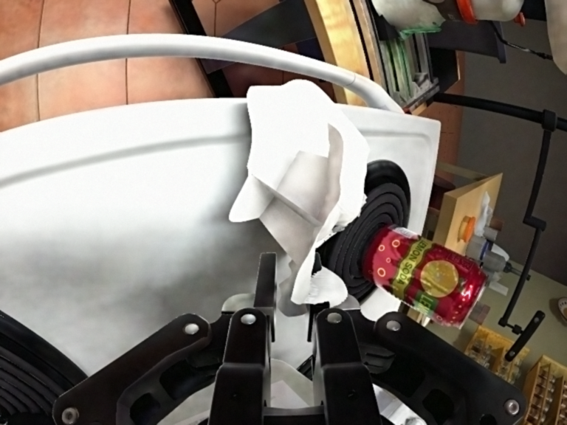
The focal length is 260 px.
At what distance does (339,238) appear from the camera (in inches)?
8.48

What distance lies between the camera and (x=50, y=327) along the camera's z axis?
3.91 inches

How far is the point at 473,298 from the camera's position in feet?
0.528

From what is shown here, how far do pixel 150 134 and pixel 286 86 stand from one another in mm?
72

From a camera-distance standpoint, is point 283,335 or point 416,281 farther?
point 283,335

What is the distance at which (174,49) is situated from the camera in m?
0.153

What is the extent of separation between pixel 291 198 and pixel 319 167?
0.018m

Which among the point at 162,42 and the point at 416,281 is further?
the point at 416,281

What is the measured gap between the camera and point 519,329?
0.464 meters

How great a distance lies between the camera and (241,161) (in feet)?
0.493

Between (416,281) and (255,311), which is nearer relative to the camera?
(255,311)

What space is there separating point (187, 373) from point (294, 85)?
0.141 m

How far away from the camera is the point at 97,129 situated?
0.092 metres

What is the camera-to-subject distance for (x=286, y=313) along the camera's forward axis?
11.1cm

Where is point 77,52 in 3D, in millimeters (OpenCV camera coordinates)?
(-138, -107, 109)

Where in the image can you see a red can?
[452,291]

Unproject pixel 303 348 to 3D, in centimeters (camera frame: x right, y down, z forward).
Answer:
(2.4, 15.8, 27.0)

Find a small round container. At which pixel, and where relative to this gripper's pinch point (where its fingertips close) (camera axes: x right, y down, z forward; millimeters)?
(468, 224), offset (492, 5, 445)

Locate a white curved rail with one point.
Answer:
(325, 70)

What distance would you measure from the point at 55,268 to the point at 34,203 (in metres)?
0.038
